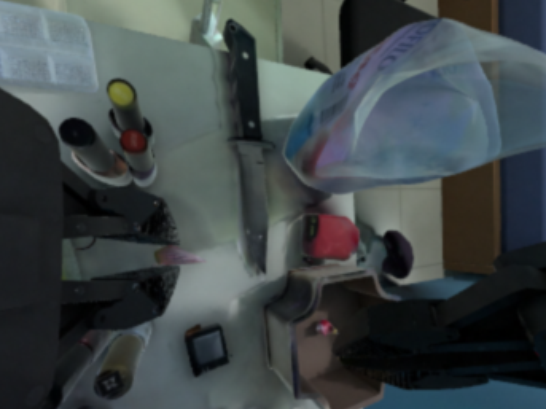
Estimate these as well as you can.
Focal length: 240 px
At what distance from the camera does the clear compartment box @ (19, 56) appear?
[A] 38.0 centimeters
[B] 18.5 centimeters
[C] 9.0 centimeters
[B] 18.5 centimeters
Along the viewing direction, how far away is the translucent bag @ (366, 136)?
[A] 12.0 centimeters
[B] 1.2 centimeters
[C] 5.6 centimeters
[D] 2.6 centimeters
[A] 12.0 centimeters
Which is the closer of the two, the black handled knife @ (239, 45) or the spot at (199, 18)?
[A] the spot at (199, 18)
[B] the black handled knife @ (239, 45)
[B] the black handled knife @ (239, 45)
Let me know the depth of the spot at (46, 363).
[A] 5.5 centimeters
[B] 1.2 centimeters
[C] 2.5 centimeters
[A] 5.5 centimeters
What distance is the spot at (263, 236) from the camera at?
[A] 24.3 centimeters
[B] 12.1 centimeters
[A] 24.3 centimeters
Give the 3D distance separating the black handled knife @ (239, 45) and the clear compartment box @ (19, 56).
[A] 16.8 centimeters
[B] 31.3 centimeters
[A] 16.8 centimeters
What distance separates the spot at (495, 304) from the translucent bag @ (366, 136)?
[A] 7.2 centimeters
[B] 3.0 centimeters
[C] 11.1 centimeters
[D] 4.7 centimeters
[C] 11.1 centimeters
